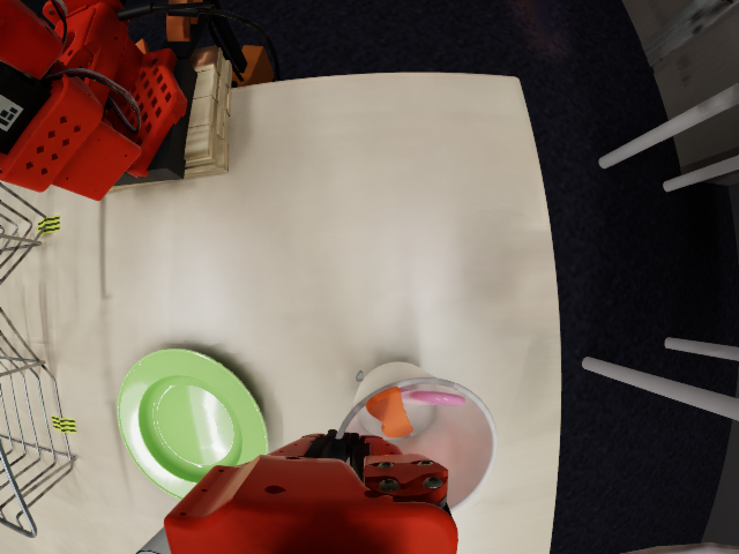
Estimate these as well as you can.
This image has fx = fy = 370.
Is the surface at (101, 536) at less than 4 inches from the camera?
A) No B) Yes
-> A
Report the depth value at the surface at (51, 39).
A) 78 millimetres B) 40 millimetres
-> A
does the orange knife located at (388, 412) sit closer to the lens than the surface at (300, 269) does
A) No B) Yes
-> B
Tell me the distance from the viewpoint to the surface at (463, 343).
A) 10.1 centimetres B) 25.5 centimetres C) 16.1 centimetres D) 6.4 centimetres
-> B
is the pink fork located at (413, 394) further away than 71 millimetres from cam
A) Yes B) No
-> A
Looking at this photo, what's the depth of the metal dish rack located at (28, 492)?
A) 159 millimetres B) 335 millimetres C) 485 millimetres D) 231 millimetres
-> A
